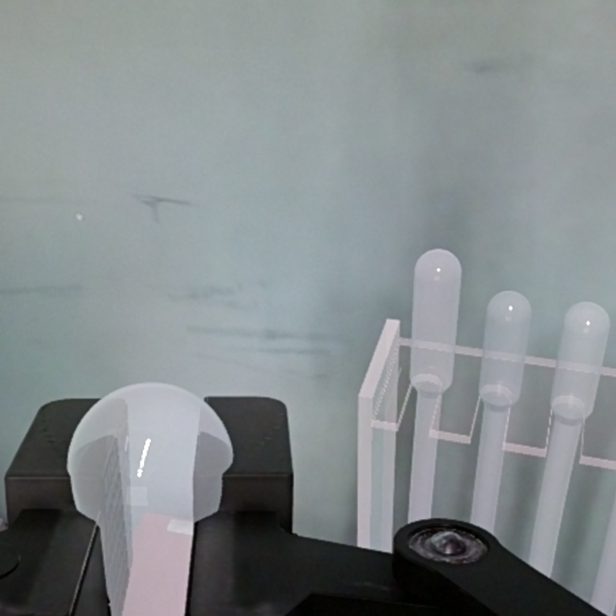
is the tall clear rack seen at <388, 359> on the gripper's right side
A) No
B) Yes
B
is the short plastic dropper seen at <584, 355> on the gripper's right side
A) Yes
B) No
A
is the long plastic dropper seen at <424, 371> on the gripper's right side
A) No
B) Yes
B
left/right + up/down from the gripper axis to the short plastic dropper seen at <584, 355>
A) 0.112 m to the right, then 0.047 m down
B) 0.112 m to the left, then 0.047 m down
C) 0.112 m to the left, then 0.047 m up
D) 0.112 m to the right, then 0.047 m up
A
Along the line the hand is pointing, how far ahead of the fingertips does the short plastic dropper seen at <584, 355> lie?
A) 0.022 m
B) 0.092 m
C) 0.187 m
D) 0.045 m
C
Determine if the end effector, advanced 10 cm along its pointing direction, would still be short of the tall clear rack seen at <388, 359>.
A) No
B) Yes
B
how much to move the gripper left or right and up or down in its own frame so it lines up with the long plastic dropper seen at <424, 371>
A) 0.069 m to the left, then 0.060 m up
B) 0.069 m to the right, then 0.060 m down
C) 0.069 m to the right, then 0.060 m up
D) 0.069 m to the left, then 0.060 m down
B
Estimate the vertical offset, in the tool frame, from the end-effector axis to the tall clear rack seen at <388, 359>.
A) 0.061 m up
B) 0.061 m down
B
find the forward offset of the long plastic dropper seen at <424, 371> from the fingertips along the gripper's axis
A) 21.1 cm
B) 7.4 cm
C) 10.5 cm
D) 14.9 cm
A
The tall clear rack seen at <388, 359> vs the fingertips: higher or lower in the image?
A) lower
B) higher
B
